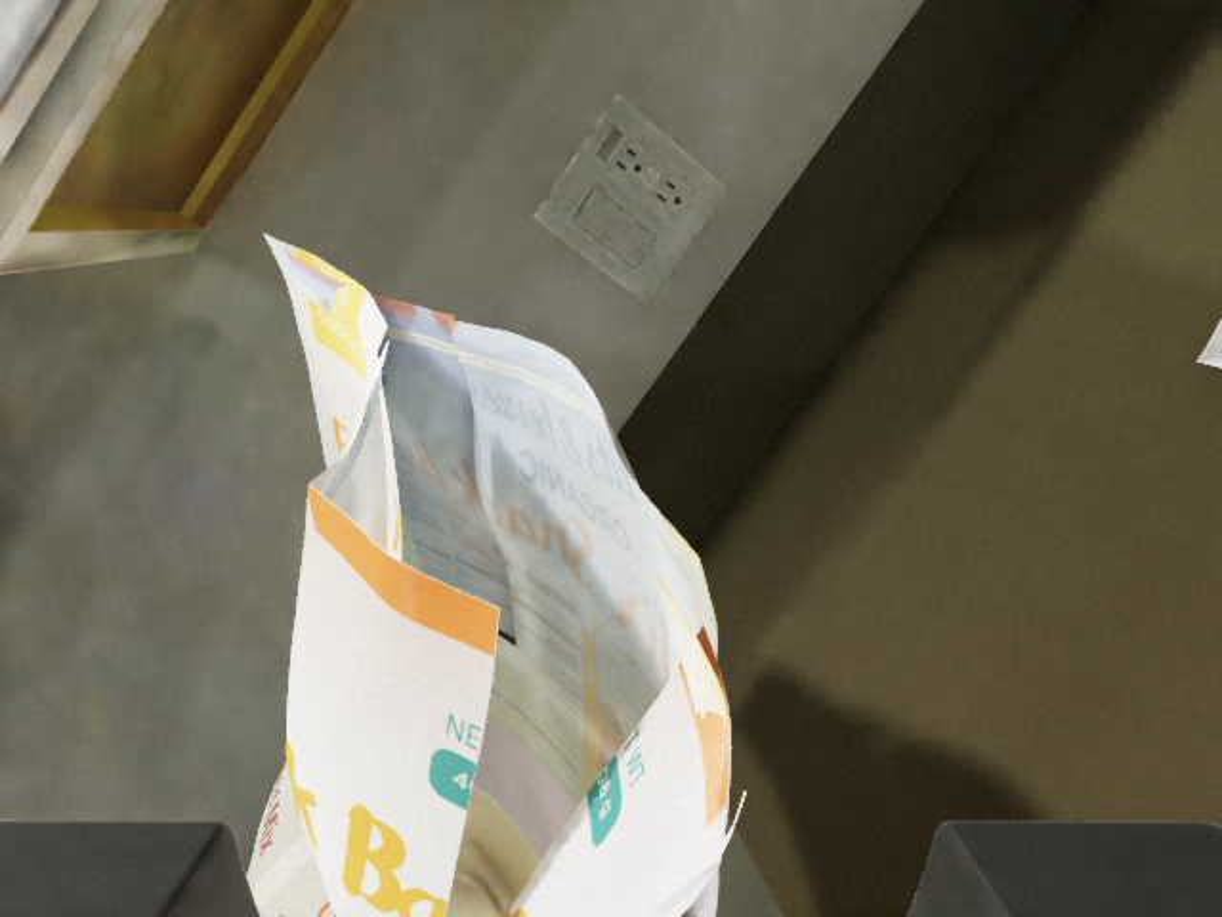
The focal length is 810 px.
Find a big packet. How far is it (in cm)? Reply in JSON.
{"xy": [585, 753], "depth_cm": 28.0}
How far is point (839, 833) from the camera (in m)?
0.401
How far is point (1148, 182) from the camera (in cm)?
46.9
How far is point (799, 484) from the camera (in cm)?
59.4
